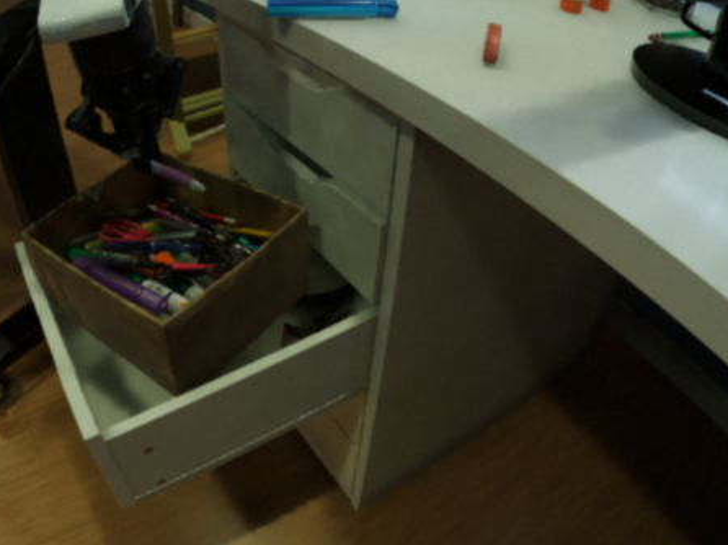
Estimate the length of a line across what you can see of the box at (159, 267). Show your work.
True size ~ 23.1 cm
Edges: (88, 332), (248, 186)
Apparent size = sqrt((248 - 88)**2 + (332 - 186)**2) = 217 px
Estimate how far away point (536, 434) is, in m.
1.00
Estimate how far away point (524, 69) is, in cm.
41.4
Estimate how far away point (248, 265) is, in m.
0.53
